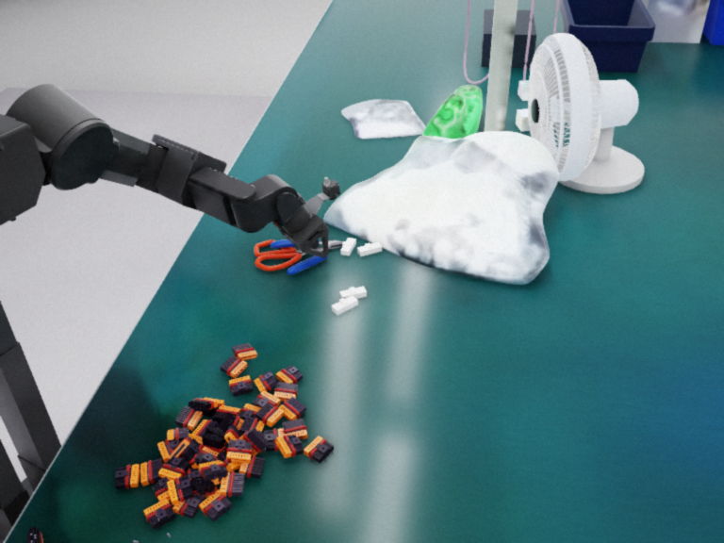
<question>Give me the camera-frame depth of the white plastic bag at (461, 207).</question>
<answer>Its depth is about 145 cm.</answer>
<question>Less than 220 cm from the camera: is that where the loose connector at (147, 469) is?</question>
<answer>Yes.</answer>
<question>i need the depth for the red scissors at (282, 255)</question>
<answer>Roughly 146 cm from the viewpoint.</answer>
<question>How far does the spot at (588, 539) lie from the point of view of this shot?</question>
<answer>It's about 94 cm away.</answer>
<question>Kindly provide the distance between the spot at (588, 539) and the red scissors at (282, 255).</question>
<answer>That's roughly 79 cm.</answer>
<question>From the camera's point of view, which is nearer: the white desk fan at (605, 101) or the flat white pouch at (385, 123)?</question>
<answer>The white desk fan is nearer the lens.</answer>
